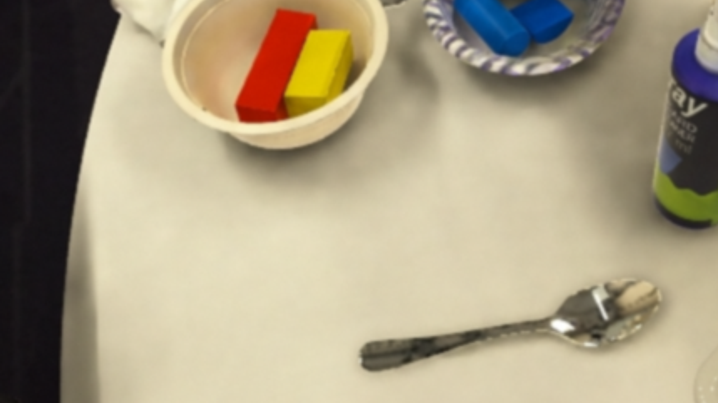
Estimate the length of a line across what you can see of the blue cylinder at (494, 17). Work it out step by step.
Real size ≈ 2.8 cm
Edges: (477, 34), (505, 7)
Size in the image = √((505 - 477)² + (34 - 7)²) = 39 px
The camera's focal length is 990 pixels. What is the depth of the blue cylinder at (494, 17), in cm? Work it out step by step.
Distance from the camera = focal length × real size / size in the image = 990 × 2.8 / 39 = 71.1 cm
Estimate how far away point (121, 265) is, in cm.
63.7
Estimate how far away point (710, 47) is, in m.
0.506
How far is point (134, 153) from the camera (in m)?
0.694
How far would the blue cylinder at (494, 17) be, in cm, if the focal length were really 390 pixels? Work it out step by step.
Distance from the camera = focal length × real size / size in the image = 390 × 2.8 / 39 = 28.0 cm
